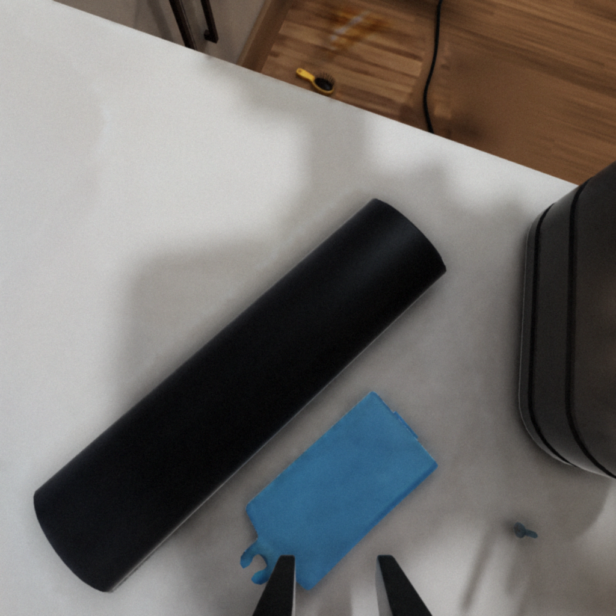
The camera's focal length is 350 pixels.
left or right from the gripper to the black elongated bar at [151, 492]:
left
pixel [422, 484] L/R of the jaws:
right
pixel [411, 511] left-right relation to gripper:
right
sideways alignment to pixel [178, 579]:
5 cm to the left
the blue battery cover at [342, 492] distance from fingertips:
3 cm
